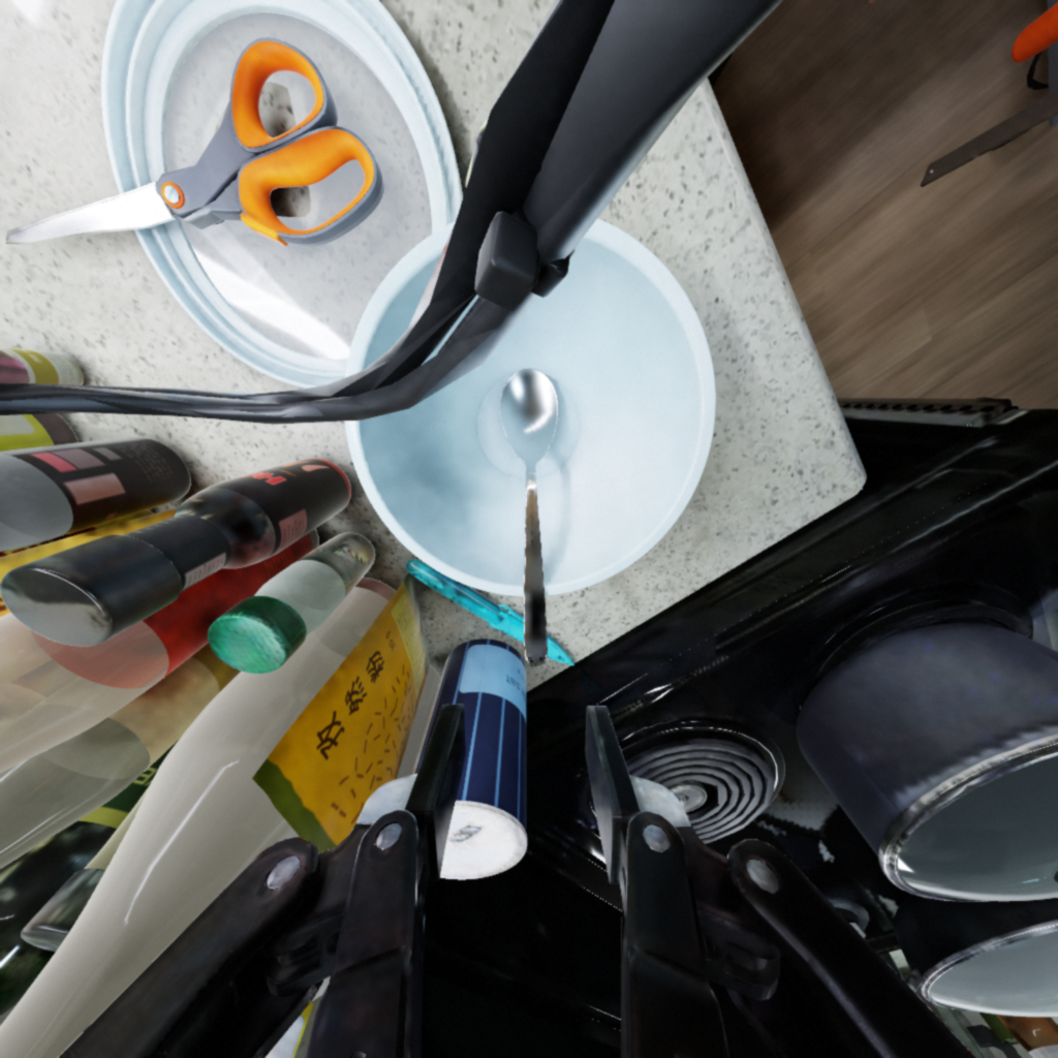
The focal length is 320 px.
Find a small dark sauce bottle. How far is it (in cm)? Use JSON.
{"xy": [232, 514], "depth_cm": 15.5}
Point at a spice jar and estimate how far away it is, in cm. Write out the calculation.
Location: (343, 569)
Edges: (301, 557), (343, 600)
Size in the image = √((343 − 301)² + (600 − 557)²) = 60 px
Real size ≈ 4.0 cm
Depth = focal length × real size ÷ size in the image = 320 × 4.0 ÷ 60 = 21.3 cm
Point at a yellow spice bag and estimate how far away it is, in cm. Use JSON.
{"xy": [325, 779], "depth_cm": 16.3}
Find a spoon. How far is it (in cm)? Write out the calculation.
Location: (530, 386)
Edges: (529, 367), (529, 664)
Size in the image = 664 − 367 = 297 px
Real size ≈ 19.4 cm
Depth = focal length × real size ÷ size in the image = 320 × 19.4 ÷ 297 = 20.9 cm
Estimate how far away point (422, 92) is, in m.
0.16
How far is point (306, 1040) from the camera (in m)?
0.24
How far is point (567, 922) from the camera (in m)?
0.35
